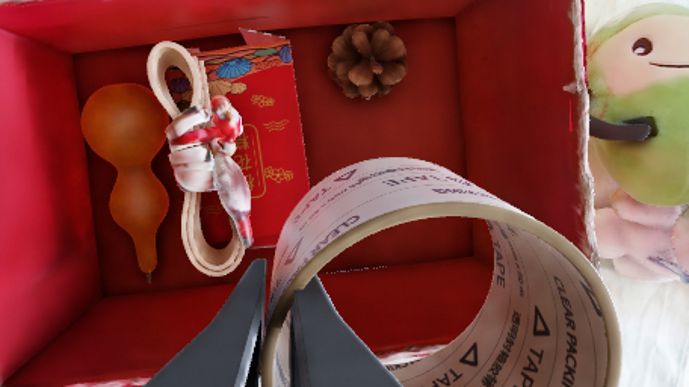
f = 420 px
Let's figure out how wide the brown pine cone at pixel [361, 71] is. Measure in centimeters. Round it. 5 cm
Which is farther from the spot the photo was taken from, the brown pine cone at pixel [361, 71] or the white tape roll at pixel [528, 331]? The brown pine cone
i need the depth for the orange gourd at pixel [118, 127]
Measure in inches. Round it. 10 in
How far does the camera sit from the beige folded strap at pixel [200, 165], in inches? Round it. 8 in
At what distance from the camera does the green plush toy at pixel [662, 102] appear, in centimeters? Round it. 22 cm
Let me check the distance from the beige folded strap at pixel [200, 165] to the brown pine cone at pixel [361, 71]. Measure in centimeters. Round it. 12 cm
